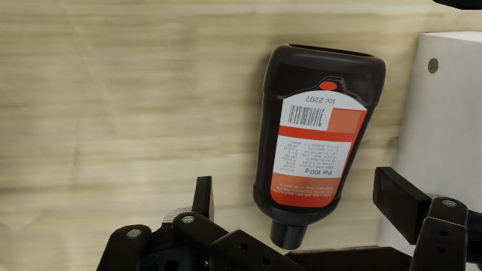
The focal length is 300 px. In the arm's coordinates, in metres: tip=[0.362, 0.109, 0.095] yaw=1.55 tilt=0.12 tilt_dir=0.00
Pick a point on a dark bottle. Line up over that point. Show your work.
Dark bottle: at (291, 177)
Going straight down, the gripper lands at: (276, 146)
Gap right in the picture ≈ 0.010 m
Gap up in the picture ≈ -0.024 m
Picture right, in the arm's axes = (cos(yaw), sin(yaw)) = (cos(1.55), sin(1.55)) = (0.021, 1.000)
Picture up, in the arm's axes = (-sin(yaw), cos(yaw)) = (-1.000, 0.021)
Move = gap right * picture right + gap up * picture up = 0.010 * (0.021, 1.000) + (-0.024) * (-1.000, 0.021) = (0.024, 0.009) m
New position = tip + move = (0.362, 0.109) + (0.024, 0.009) = (0.386, 0.118) m
Distance to move = sqrt(0.024^2 + 0.009^2) = 0.026 m
Lined up to begin with (within 0.02 m)? 0.026 >= 0.02, so no
